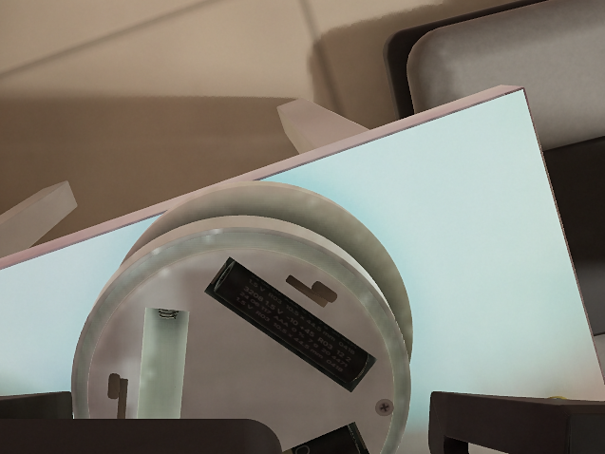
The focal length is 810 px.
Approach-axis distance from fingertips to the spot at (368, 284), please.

approx. 0.014 m

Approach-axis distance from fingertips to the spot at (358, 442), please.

approx. 0.018 m

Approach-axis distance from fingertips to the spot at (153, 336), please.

approx. 0.019 m

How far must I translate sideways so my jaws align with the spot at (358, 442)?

0.030 m to the right

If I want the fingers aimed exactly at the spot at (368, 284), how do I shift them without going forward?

0.031 m to the right, 0.030 m up

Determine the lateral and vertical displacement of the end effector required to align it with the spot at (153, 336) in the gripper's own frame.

0.026 m to the left, 0.015 m up

